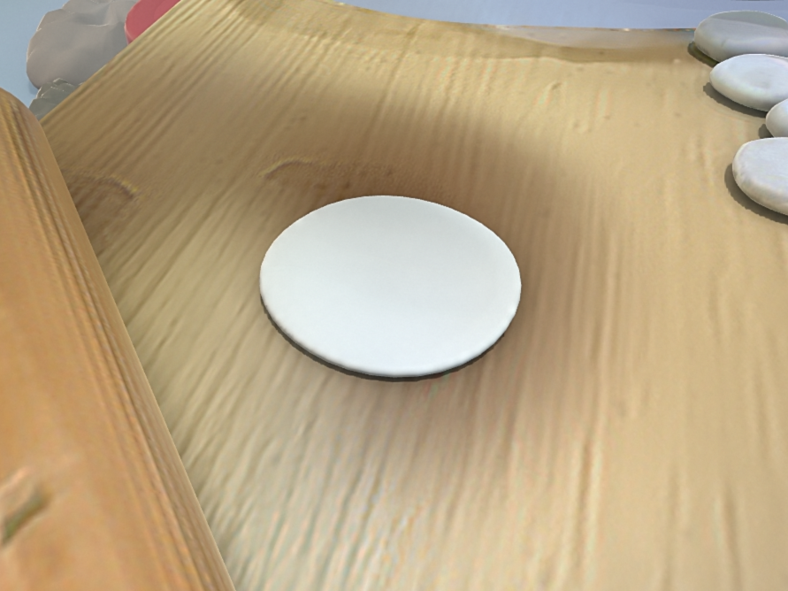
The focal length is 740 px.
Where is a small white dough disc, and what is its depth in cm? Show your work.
Location: (411, 272)
Opposite edges: (260, 271), (519, 300)
Apparent size = √((519 − 260)² + (300 − 271)²) = 261 px
Real size ≈ 5.0 cm
Distance = focal length × real size / apparent size = 740 × 5.0 / 261 = 14.2 cm
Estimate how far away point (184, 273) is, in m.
0.149
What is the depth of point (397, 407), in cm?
12.3
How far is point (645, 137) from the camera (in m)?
0.184
